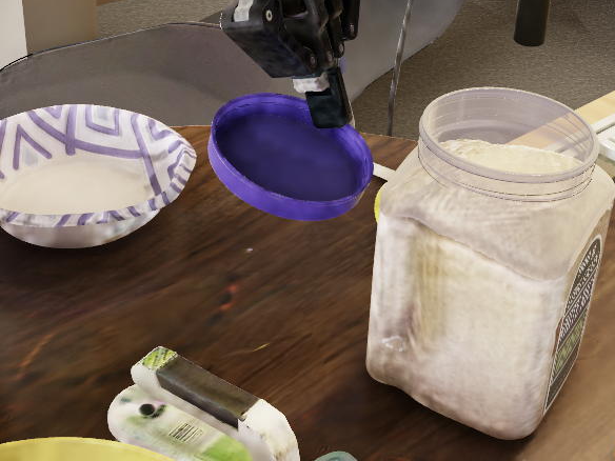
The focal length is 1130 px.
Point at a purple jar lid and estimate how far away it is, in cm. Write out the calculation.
Pixel: (294, 158)
Edge pixels: (214, 116), (361, 198)
Size in pixels = √((361 − 214)² + (198 − 116)²) = 168 px
Real size ≈ 9.5 cm
Distance = focal length × real size ÷ size in pixels = 1130 × 9.5 ÷ 168 = 63.9 cm
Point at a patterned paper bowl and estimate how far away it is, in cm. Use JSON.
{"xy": [99, 196], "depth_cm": 74.3}
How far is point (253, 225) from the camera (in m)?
0.731
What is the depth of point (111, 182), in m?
0.757
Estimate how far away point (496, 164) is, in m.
0.559
